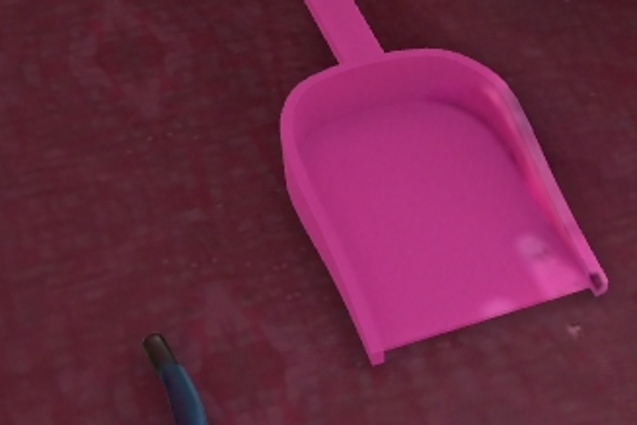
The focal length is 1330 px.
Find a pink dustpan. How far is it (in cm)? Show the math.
Position in the image: (458, 186)
Endpoints: (300, 218), (521, 107)
Size in pixels = √((521 - 300)² + (218 - 107)²) = 247 px
Real size ≈ 8.7 cm
Distance = focal length · real size / size in pixels = 1330 · 8.7 / 247 = 46.8 cm
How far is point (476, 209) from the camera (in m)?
0.455
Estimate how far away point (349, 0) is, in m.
0.492
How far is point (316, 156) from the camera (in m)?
0.467
